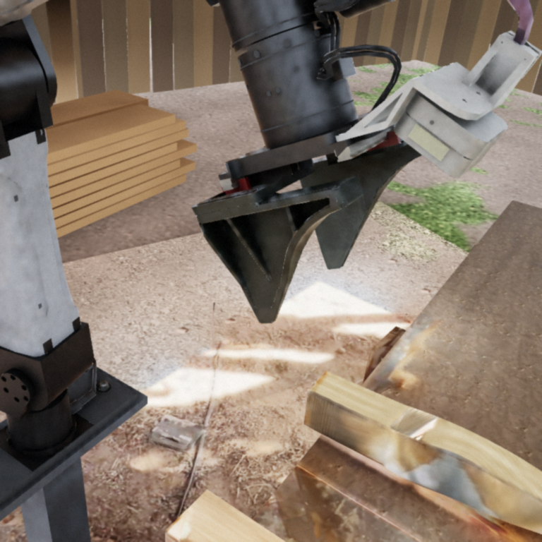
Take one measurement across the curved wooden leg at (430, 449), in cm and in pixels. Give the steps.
True span ≈ 7.4 cm
Edge pixels: (416, 484), (443, 419)
Span in the image = √((443 − 416)² + (484 − 419)²) = 70 px
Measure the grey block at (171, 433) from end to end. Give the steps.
True span ≈ 10.5 cm
Edge pixels: (155, 429), (191, 440)
Span in the image = √((191 − 155)² + (440 − 429)²) = 38 px
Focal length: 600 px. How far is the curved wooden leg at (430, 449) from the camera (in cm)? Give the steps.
Distance = focal length × true span / span in the image = 600 × 7.4 / 70 = 63.4 cm
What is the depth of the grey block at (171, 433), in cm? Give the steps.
Distance = focal length × true span / span in the image = 600 × 10.5 / 38 = 165.8 cm
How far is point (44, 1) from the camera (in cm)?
40.7
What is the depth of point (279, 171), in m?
0.346
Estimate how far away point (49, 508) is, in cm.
67.2
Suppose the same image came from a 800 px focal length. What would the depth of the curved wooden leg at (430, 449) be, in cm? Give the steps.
Distance = focal length × true span / span in the image = 800 × 7.4 / 70 = 84.6 cm
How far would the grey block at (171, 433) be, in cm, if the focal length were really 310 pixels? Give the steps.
Distance = focal length × true span / span in the image = 310 × 10.5 / 38 = 85.7 cm
